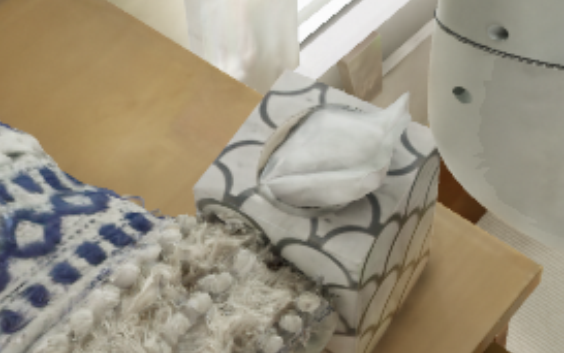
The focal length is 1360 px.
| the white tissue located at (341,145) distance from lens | 78.7 centimetres |
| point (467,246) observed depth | 93.2 centimetres |
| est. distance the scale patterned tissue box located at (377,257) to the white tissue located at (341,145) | 6.8 centimetres |
